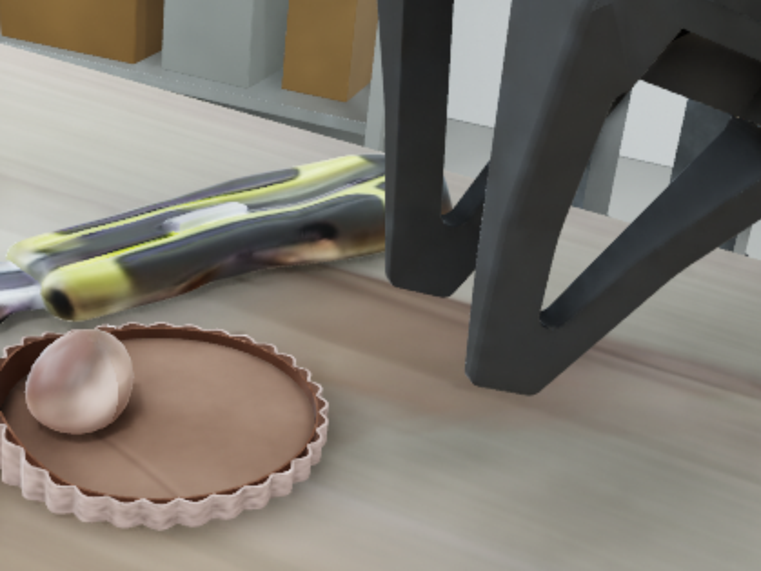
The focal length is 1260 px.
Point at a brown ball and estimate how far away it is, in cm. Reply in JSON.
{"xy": [88, 360], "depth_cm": 28.3}
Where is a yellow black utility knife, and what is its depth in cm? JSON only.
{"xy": [168, 268], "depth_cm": 35.3}
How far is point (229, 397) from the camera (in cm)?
30.9
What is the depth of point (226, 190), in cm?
39.3
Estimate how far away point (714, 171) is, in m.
0.208
